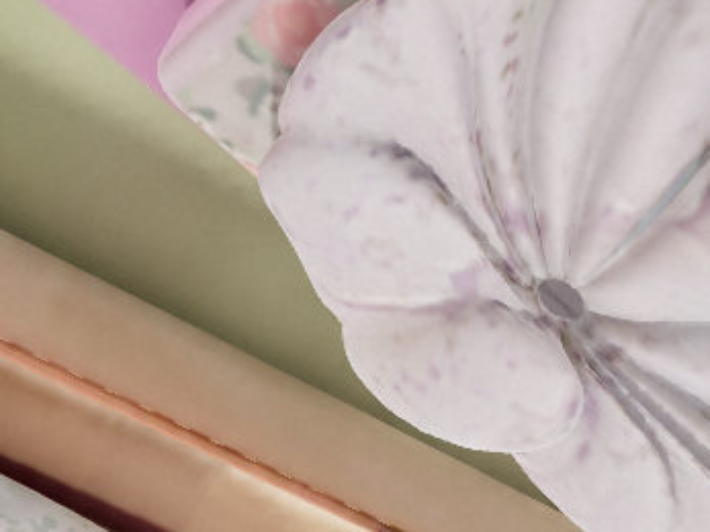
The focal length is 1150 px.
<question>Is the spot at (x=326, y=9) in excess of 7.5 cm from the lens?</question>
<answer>Yes</answer>
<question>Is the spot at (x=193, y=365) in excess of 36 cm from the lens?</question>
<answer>No</answer>
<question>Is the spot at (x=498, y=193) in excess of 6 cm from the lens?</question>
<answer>Yes</answer>
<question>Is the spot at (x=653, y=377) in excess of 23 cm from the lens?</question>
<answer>No</answer>
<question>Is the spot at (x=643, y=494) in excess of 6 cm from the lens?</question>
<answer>Yes</answer>
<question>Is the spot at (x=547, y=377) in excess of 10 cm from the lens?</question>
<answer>Yes</answer>
